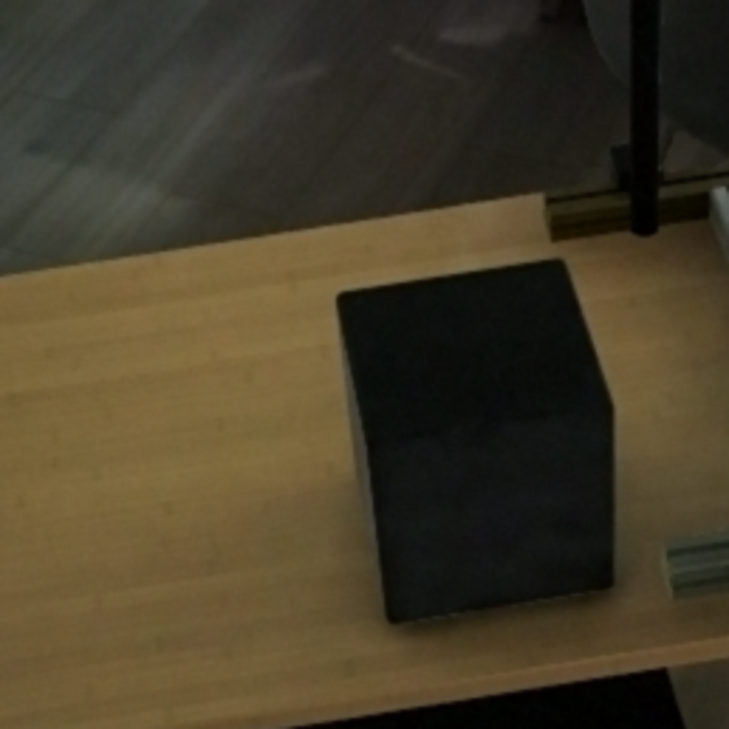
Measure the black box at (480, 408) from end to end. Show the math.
True size ≈ 26.9 cm
Edge pixels: (458, 274), (512, 604)
Size in the image = √((512 − 458)² + (604 − 274)²) = 334 px
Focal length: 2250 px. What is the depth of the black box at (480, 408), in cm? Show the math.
Depth = focal length × true size / size in the image = 2250 × 26.9 / 334 = 181.2 cm
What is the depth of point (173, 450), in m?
1.992
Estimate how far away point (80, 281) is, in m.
2.177
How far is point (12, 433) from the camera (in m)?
2.026
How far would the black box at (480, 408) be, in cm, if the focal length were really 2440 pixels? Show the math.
Depth = focal length × true size / size in the image = 2440 × 26.9 / 334 = 196.5 cm
